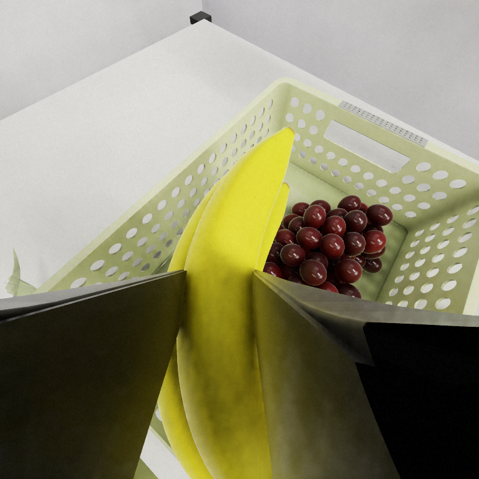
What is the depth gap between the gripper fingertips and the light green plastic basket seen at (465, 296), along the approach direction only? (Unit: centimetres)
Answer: 1.2
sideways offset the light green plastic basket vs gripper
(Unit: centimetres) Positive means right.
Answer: 14.7
